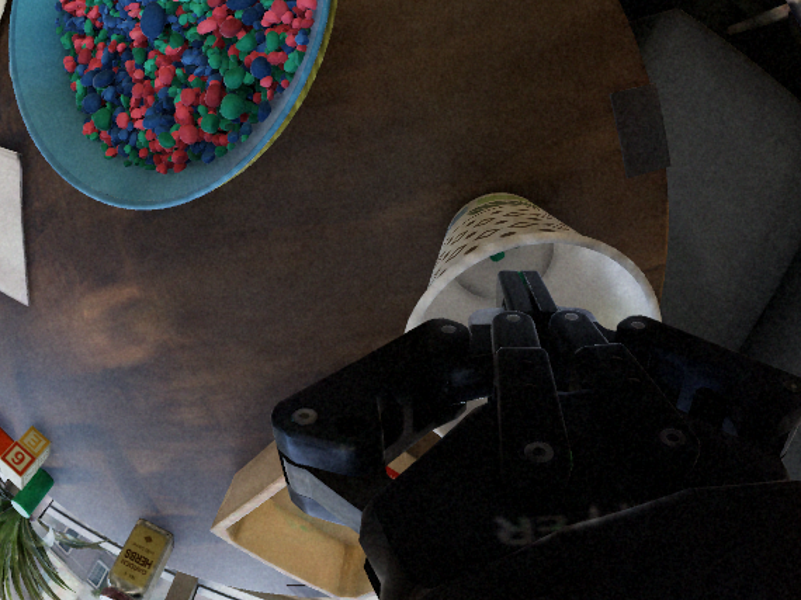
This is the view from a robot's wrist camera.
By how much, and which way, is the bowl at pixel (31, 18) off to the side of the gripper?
Left: 0.232 m
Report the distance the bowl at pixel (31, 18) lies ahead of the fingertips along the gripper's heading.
0.017 m
